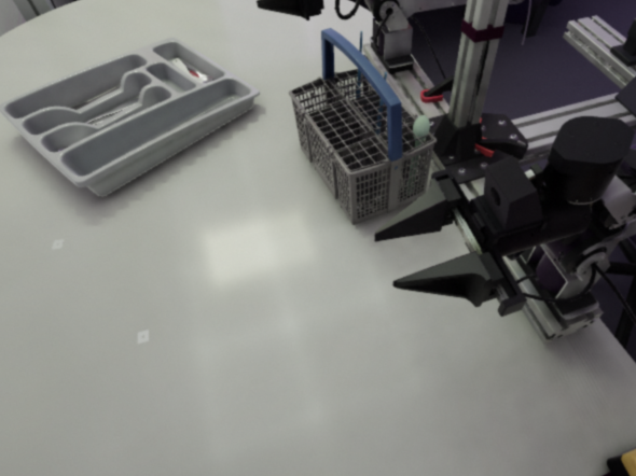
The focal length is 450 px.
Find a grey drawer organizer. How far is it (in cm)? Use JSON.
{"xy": [148, 131], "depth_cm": 81.4}
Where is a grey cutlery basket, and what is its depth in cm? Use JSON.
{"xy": [343, 170], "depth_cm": 65.3}
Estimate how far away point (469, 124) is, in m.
0.720
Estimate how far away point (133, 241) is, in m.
0.699
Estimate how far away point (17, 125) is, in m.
0.763
